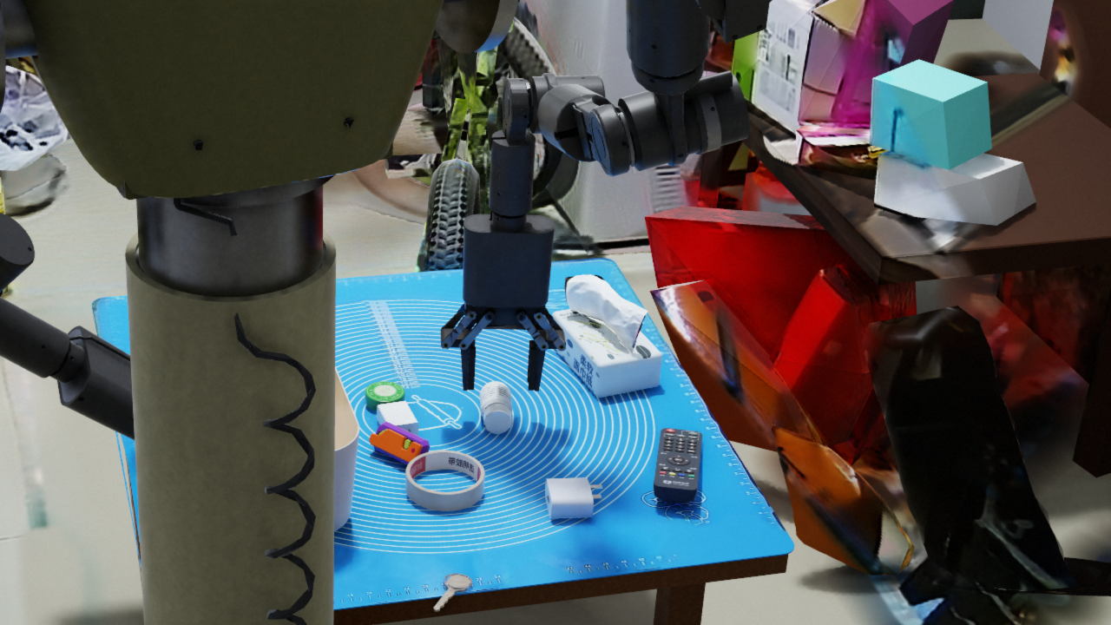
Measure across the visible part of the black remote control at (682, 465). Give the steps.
True size ~ 4.7 cm
Edge pixels: (656, 463), (699, 467)
Size in pixels = sqrt((699 - 656)**2 + (467 - 463)**2) = 43 px
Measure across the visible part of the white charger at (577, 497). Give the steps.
True size ~ 6.2 cm
Edge pixels: (545, 497), (601, 497)
Size in pixels = 601 - 545 = 56 px
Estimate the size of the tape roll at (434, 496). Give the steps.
True size ~ 8.4 cm
Edge pixels: (405, 480), (484, 480)
Size in pixels = 484 - 405 = 79 px
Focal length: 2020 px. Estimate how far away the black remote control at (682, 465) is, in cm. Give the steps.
Depth = focal length * true size / size in pixels = 2020 * 4.7 / 43 = 220.8 cm
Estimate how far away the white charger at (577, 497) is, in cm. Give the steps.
Depth = focal length * true size / size in pixels = 2020 * 6.2 / 56 = 223.6 cm
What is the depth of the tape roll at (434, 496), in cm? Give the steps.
Depth = focal length * true size / size in pixels = 2020 * 8.4 / 79 = 214.8 cm
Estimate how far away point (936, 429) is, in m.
2.734
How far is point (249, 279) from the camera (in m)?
1.459
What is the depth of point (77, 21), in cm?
128.9
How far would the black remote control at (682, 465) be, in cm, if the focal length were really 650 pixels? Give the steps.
Depth = focal length * true size / size in pixels = 650 * 4.7 / 43 = 71.0 cm
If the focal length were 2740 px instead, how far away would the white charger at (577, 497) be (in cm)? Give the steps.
Depth = focal length * true size / size in pixels = 2740 * 6.2 / 56 = 303.4 cm
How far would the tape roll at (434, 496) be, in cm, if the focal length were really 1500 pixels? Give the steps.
Depth = focal length * true size / size in pixels = 1500 * 8.4 / 79 = 159.5 cm
